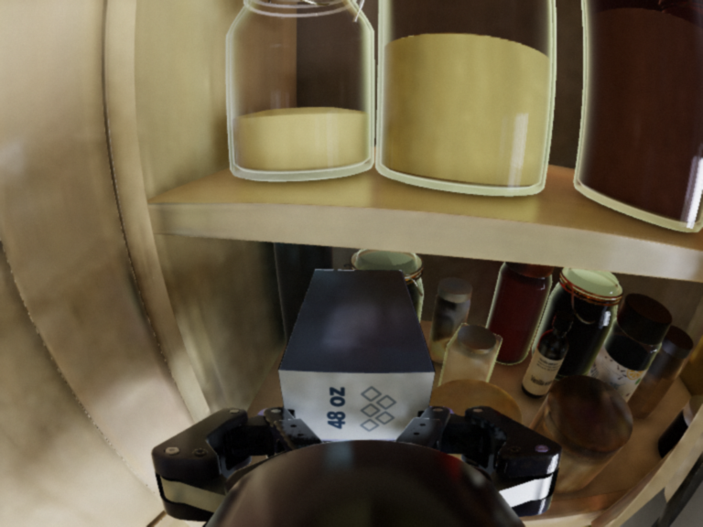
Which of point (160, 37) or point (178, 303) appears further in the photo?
point (178, 303)

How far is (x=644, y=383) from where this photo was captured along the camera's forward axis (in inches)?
9.74

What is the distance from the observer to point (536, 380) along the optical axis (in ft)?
1.007

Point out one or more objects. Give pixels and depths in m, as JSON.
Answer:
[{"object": "short clear jar", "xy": [306, 56], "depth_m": 0.151}, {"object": "vanilla bottle", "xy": [541, 360], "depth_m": 0.298}]

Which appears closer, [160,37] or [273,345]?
[160,37]

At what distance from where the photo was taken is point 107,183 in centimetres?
11.1

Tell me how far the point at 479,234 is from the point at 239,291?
230mm

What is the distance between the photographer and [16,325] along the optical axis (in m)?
0.082

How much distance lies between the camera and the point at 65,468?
0.099 meters

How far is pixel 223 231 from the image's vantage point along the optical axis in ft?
0.509

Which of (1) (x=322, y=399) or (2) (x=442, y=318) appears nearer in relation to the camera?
(1) (x=322, y=399)

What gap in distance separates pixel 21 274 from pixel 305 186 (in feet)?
0.487

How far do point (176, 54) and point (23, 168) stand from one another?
13.1 centimetres

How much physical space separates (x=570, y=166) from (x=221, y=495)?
449mm

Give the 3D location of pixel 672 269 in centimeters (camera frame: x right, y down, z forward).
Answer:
(17.0, 0.3, 11.2)

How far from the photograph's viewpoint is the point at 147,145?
0.157 m

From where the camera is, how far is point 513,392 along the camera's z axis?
13.05 inches

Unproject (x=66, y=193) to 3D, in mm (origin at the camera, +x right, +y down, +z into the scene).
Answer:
(-116, -29, 94)
